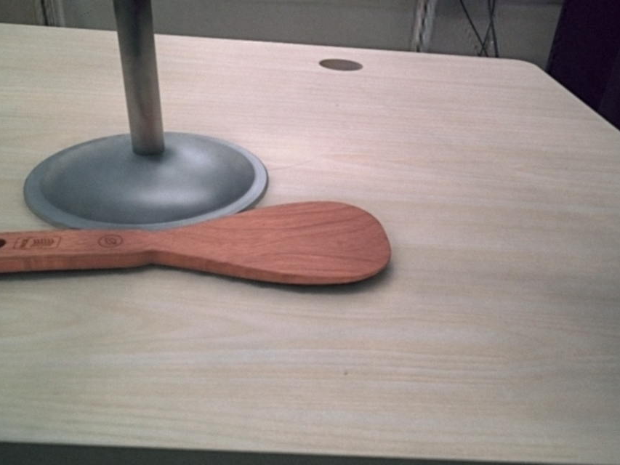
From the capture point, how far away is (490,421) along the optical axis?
0.685ft

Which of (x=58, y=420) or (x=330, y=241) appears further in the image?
(x=330, y=241)

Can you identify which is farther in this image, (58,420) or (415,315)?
(415,315)

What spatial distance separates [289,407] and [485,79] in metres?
0.522

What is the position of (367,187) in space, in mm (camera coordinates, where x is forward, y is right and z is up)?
(371, 39, 30)

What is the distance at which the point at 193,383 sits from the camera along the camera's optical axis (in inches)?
8.52

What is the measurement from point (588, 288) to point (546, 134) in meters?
0.234

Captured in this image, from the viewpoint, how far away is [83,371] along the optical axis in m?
0.219

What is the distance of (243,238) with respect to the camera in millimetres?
293

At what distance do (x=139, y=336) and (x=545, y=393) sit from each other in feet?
0.556

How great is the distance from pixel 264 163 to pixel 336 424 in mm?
229

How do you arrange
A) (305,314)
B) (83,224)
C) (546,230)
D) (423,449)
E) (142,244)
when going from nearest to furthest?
1. (423,449)
2. (305,314)
3. (142,244)
4. (83,224)
5. (546,230)

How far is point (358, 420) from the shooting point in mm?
206

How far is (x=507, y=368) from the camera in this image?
0.233 meters

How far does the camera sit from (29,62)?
56.6 centimetres

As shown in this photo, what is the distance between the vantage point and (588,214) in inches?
14.09

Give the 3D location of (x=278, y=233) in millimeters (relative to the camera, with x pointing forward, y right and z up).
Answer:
(299, -17, -1)
